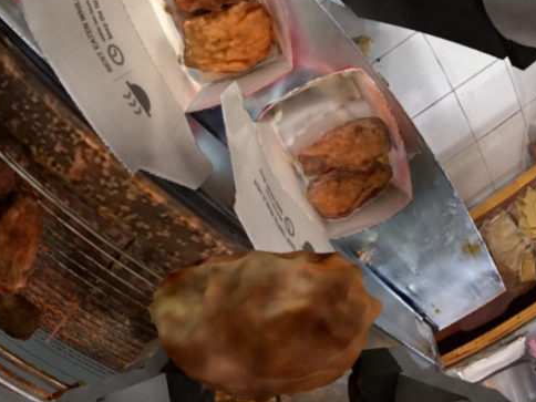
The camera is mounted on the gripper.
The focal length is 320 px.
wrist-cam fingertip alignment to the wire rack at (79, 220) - 16 cm to the left, 3 cm up
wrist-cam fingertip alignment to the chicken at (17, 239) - 21 cm to the left, 2 cm up
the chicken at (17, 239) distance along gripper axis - 10 cm
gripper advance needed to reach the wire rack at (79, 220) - 13 cm
